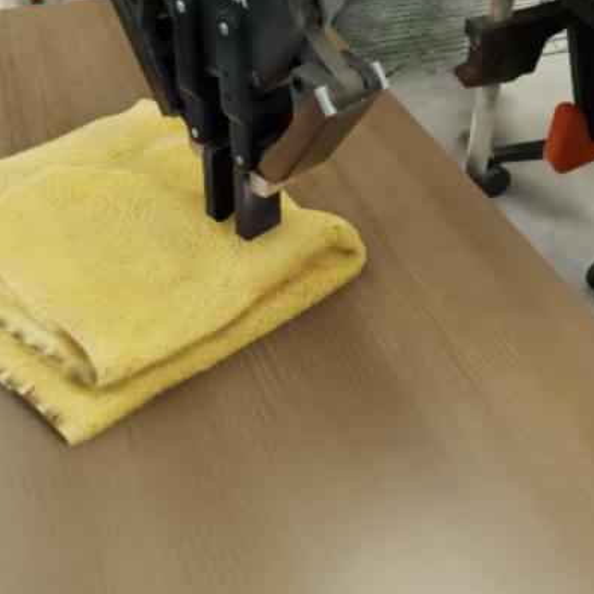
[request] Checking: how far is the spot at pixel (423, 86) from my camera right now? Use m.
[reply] 2.114 m
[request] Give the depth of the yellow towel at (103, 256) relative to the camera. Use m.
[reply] 0.452 m
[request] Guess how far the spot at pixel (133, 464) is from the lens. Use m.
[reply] 0.380 m
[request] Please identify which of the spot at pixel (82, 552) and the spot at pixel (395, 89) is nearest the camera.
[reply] the spot at pixel (82, 552)
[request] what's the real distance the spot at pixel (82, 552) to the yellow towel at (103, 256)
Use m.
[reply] 0.152 m
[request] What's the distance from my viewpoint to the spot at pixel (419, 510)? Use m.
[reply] 0.360 m
